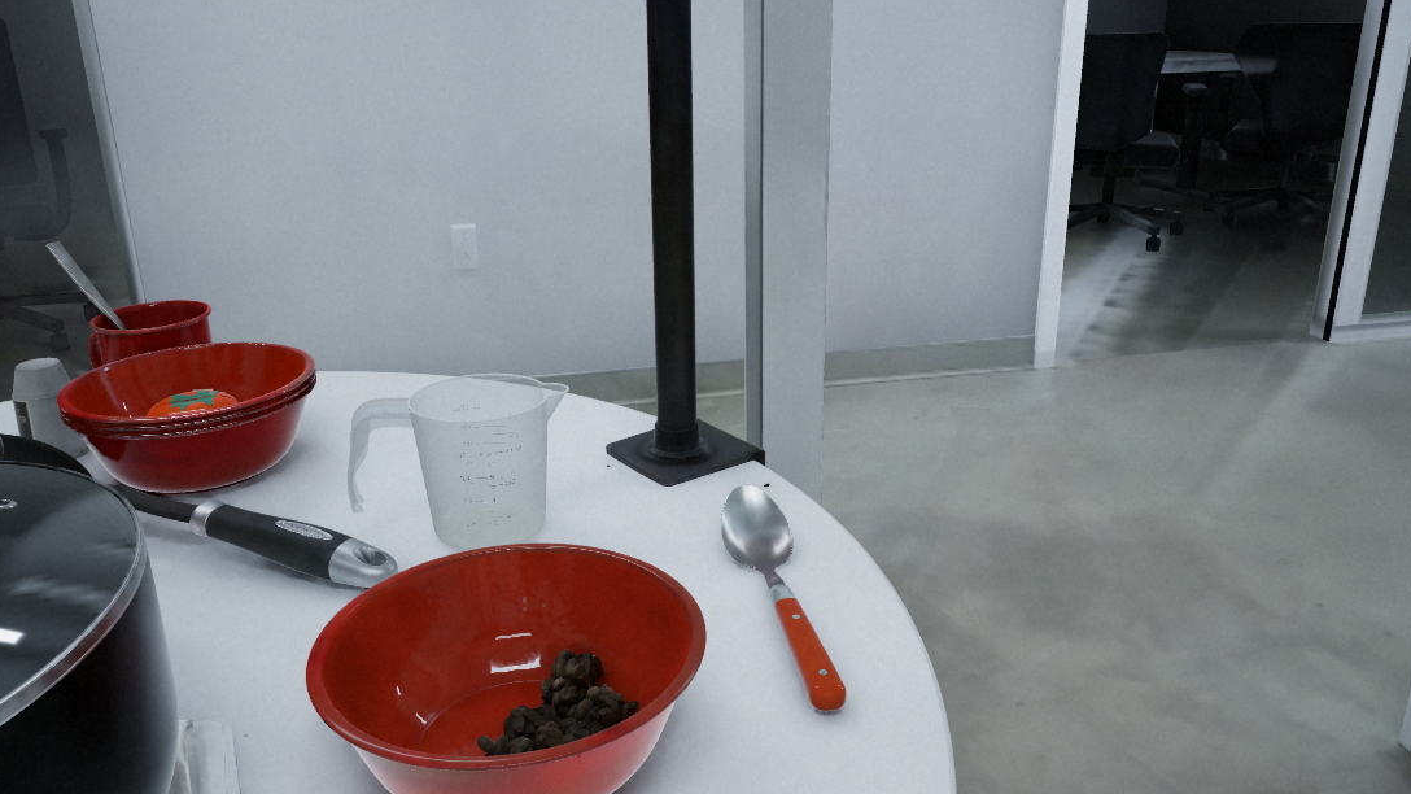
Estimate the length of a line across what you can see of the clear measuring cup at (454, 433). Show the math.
Actual span ≈ 10.0 cm
Edge pixels: (436, 534), (465, 375)
Span in pixels = √((465 - 436)² + (534 - 375)²) = 162 px
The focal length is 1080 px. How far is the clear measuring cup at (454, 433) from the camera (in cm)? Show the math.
Depth = focal length · actual span / span in pixels = 1080 · 10.0 / 162 = 66.7 cm
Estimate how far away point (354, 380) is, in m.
0.933
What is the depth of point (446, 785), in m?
0.386
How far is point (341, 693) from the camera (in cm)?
44.1
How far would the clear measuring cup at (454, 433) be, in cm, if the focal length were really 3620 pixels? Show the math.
Depth = focal length · actual span / span in pixels = 3620 · 10.0 / 162 = 223.5 cm
